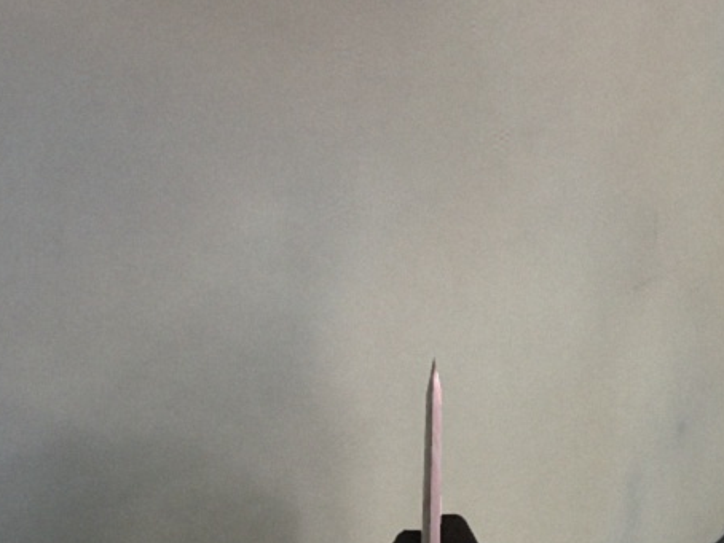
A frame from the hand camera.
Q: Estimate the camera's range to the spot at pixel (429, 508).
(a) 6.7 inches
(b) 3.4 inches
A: (b) 3.4 inches
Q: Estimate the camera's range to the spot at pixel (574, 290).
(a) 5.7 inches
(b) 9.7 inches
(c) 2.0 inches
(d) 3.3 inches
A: (b) 9.7 inches
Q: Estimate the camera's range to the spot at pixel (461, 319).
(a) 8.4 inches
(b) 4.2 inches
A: (a) 8.4 inches
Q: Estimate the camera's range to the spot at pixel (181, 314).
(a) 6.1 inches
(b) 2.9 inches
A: (a) 6.1 inches
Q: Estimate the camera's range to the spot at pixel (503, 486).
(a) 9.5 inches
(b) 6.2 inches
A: (a) 9.5 inches
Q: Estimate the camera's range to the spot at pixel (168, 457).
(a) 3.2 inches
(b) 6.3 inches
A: (b) 6.3 inches
